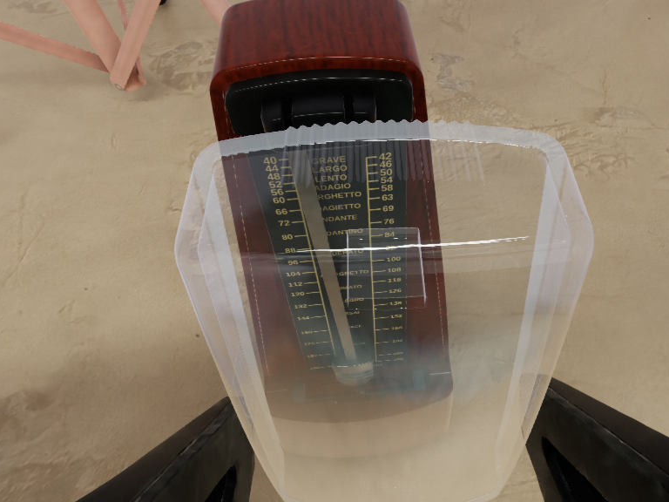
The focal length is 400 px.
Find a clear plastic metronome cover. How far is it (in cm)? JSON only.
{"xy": [407, 378], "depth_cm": 4.6}
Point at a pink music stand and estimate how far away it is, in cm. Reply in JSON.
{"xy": [109, 47], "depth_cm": 28.8}
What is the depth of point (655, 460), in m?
0.054
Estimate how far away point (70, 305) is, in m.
0.254
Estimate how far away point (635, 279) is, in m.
0.271
